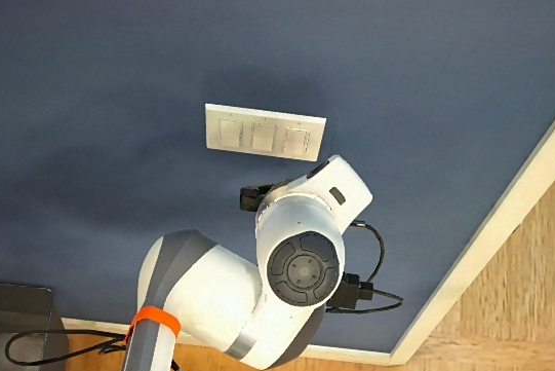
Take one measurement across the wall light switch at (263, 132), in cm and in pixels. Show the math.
Physical span ≈ 16.0 cm
Edge pixels: (206, 125), (320, 139)
Apparent span = sqrt((320 - 206)^2 + (139 - 125)^2) = 115 px
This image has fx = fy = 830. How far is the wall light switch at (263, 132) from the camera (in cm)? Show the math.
Depth = focal length * physical span / apparent span = 830 * 16.0 / 115 = 115.5 cm
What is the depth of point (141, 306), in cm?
80.3
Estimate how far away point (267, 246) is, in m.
0.780
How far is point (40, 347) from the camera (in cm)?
223.6
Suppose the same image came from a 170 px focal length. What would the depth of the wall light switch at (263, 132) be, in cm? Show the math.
Depth = focal length * physical span / apparent span = 170 * 16.0 / 115 = 23.7 cm
